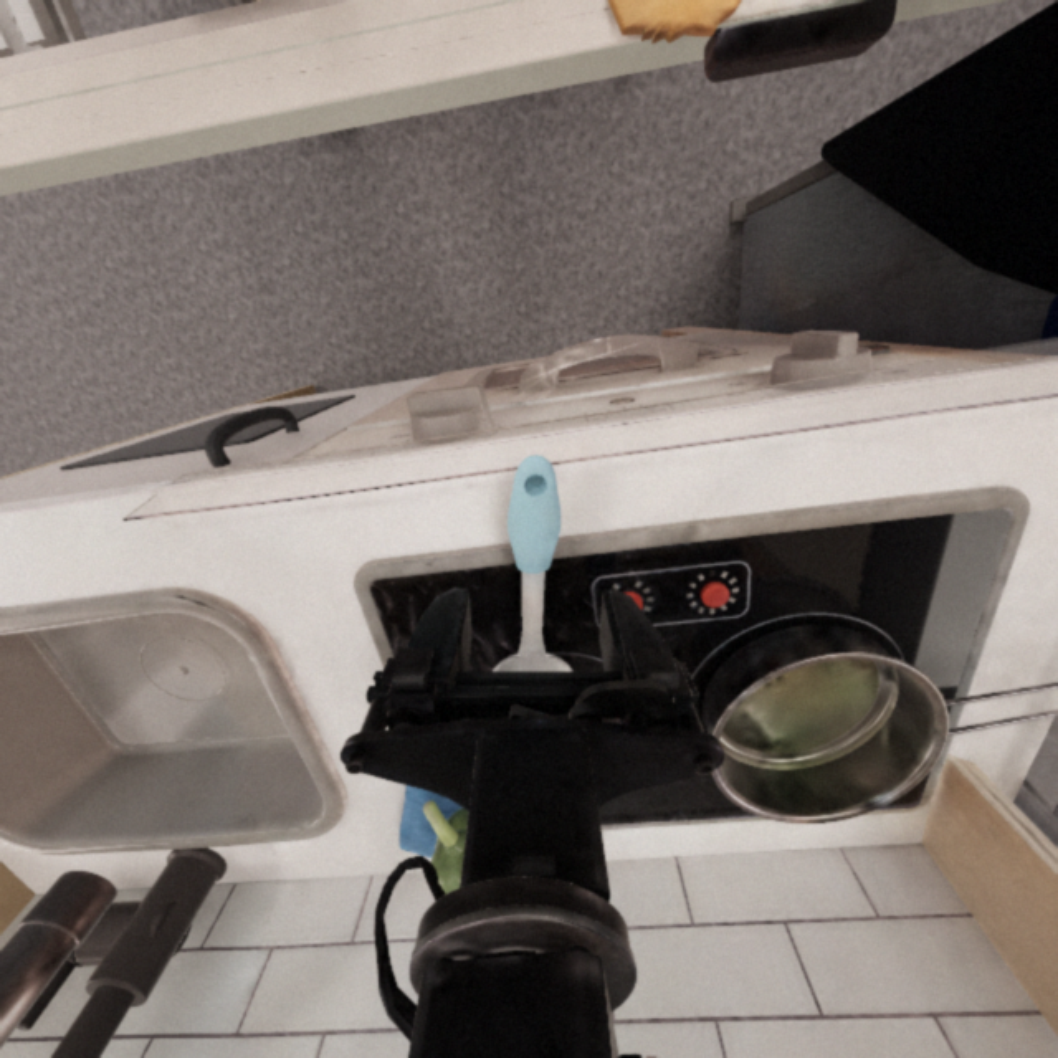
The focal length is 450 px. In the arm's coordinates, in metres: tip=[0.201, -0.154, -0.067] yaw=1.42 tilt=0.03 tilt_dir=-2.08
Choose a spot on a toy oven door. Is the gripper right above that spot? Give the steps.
Toy oven door: pixel (668, 352)
Spot straight below the gripper: (532, 600)
Gap right in the picture ≈ 0.085 m
Gap up in the picture ≈ 0.085 m
Picture right, in the arm's axes = (cos(yaw), sin(yaw)) = (cos(1.42), sin(1.42)) = (0.150, 0.989)
Picture up, in the arm's axes = (-sin(yaw), cos(yaw)) = (-0.989, 0.150)
Move = gap right * picture right + gap up * picture up = 0.085 * (0.150, 0.989) + 0.085 * (-0.989, 0.150) = (-0.071, 0.097) m
New position = tip + move = (0.201, -0.154) + (-0.071, 0.097) = (0.130, -0.057) m
Distance to move = sqrt((-0.071)^2 + 0.097^2) = 0.120 m
Lined up (within 0.02 m)? 0.120 >= 0.02, so no
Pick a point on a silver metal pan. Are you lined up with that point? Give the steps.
Silver metal pan: pixel (863, 728)
Spot straight below the gripper: (532, 600)
Gap right in the picture ≈ 0.166 m
Gap up in the picture ≈ -0.079 m
Picture right, in the arm's axes = (cos(yaw), sin(yaw)) = (cos(1.42), sin(1.42)) = (0.150, 0.989)
Picture up, in the arm's axes = (-sin(yaw), cos(yaw)) = (-0.989, 0.150)
Move = gap right * picture right + gap up * picture up = 0.166 * (0.150, 0.989) + (-0.079) * (-0.989, 0.150) = (0.103, 0.152) m
New position = tip + move = (0.201, -0.154) + (0.103, 0.152) = (0.304, -0.002) m
Distance to move = sqrt(0.103^2 + 0.152^2) = 0.184 m
Lined up (within 0.02 m)? 0.184 >= 0.02, so no
